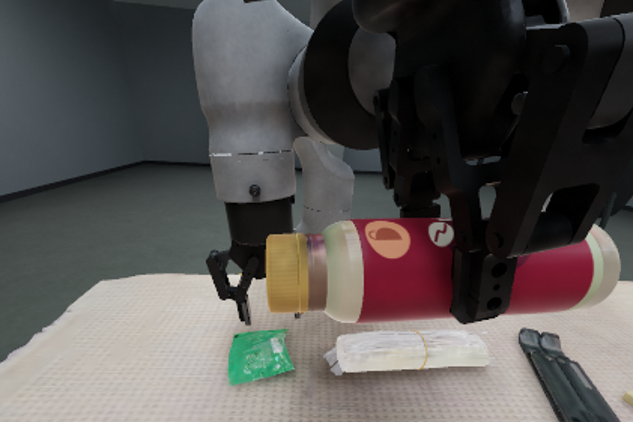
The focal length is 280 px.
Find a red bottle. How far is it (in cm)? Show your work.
Position in the image: (352, 287)
Edge pixels: (308, 272), (450, 269)
Size in the image = sqrt((450 - 308)^2 + (272 - 269)^2) = 142 px
Physical size: about 6.3 cm
Distance from the camera = focal length * physical size / size in the image = 280 * 6.3 / 142 = 12.4 cm
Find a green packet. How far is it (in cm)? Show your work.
Position in the image: (254, 356)
Edge pixels: (228, 360), (286, 351)
Size in the image = sqrt((286 - 228)^2 + (360 - 351)^2) = 59 px
Physical size: about 8.1 cm
Distance from the camera = focal length * physical size / size in the image = 280 * 8.1 / 59 = 38.4 cm
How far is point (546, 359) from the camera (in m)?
0.412
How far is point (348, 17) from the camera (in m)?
0.183
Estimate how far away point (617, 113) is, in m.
0.063
